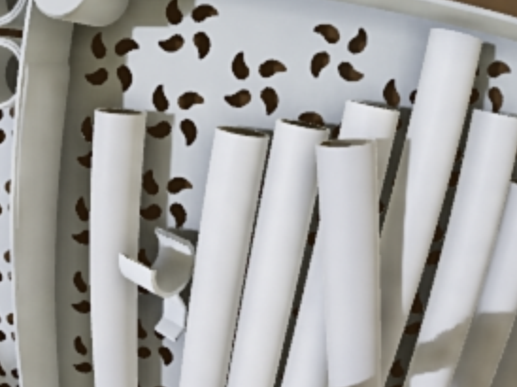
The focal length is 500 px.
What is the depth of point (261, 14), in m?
0.158
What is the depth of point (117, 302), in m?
0.160
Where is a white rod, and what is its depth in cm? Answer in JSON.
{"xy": [344, 325], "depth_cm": 14.3}
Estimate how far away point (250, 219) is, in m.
0.158
